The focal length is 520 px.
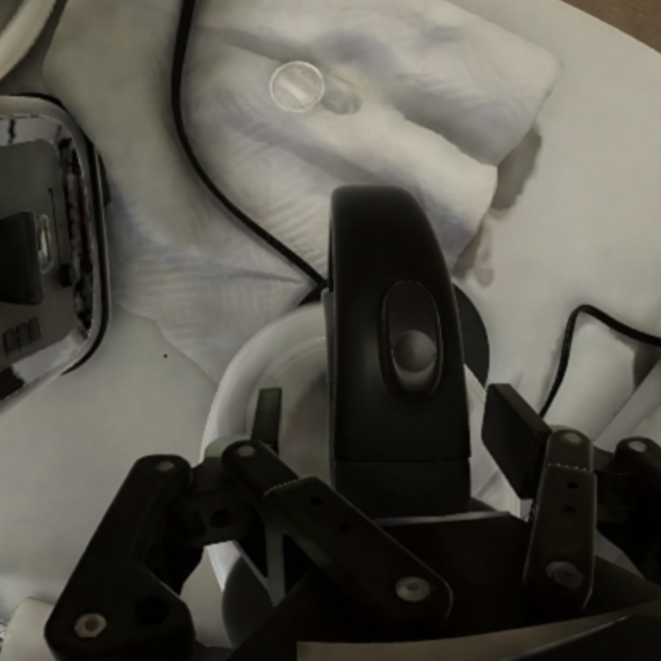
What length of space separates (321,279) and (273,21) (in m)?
0.159

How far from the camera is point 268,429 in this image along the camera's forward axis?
0.431 feet

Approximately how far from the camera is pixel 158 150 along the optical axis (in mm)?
285

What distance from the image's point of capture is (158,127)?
28.4 cm

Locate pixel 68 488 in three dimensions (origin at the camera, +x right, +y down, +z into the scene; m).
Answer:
(-0.205, 0.119, 0.356)

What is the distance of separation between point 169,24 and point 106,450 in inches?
11.50

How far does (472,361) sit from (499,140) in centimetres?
14.3

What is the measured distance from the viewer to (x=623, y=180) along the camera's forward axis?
1.075ft

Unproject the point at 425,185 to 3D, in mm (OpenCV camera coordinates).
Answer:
(54, -82, 284)

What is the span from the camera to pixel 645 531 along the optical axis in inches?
4.52

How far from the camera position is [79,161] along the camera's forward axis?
0.254 metres

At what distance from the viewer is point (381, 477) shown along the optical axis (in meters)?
0.135

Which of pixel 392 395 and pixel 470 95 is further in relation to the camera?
pixel 470 95

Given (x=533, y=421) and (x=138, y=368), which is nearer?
(x=533, y=421)

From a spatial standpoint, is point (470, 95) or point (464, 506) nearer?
point (464, 506)

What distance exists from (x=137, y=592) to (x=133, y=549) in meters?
0.011

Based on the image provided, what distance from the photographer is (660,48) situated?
3.236ft
